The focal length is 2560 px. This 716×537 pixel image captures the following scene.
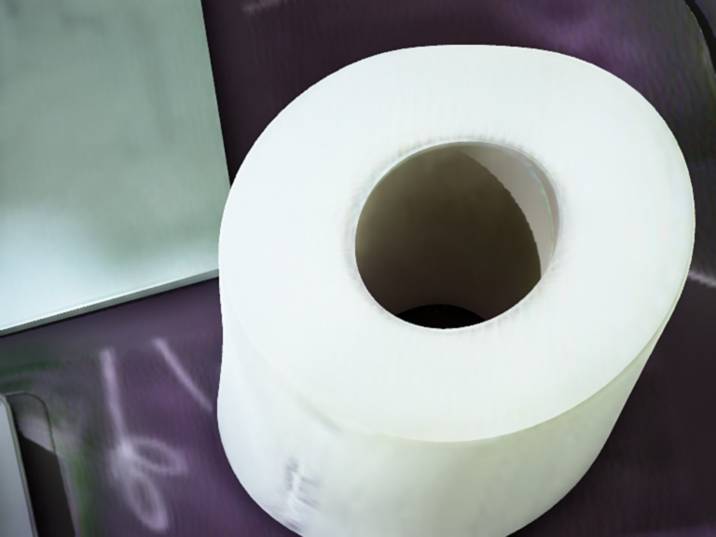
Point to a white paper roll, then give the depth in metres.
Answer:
[460, 155], 0.508 metres

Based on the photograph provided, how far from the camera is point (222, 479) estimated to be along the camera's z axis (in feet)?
1.908

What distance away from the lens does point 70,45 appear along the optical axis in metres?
0.607

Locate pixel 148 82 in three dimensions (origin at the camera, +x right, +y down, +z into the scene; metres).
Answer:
(-0.049, -0.044, 0.604)

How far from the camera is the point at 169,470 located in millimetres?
582

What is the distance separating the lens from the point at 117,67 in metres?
0.605

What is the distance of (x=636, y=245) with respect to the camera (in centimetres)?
49.5

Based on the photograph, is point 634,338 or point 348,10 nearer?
point 634,338

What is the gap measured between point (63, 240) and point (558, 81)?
140 millimetres

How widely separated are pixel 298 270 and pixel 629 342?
65 mm

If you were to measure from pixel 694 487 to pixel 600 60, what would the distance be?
4.21 inches

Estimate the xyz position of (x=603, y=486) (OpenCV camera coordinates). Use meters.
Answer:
(0.056, 0.050, 0.584)

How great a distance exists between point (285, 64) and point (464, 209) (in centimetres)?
9.3

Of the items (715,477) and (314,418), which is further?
(715,477)

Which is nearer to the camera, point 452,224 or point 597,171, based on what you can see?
point 597,171

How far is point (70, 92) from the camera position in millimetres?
603

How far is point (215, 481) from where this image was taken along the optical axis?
1.907 ft

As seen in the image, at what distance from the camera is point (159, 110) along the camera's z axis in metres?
0.602
